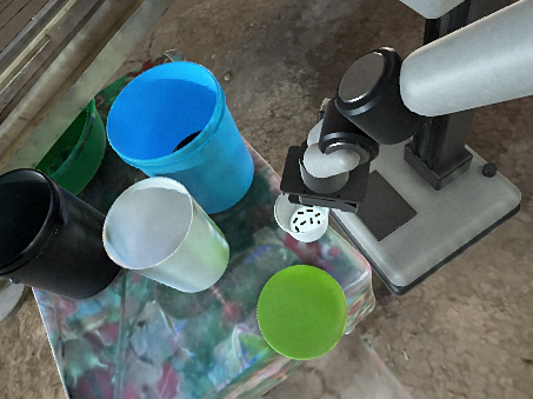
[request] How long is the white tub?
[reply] It measures roughly 0.20 meters.
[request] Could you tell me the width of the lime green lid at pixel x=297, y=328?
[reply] 0.14 meters or so.
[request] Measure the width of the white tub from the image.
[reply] I'd say 0.12 meters.
